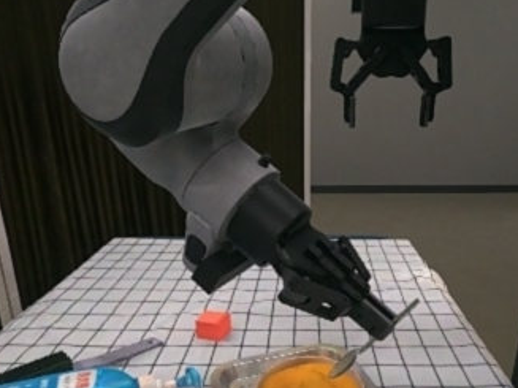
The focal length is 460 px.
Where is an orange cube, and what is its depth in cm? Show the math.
Position in the image: (211, 322)
Edge pixels: (194, 323), (231, 328)
Span in the image = √((231 − 194)² + (328 − 323)²) = 37 px
Real span ≈ 5.3 cm
Distance = focal length × real span / span in the image = 460 × 5.3 / 37 = 65.9 cm
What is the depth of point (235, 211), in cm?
41.6
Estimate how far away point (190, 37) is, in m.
0.280
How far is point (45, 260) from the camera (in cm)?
102.2
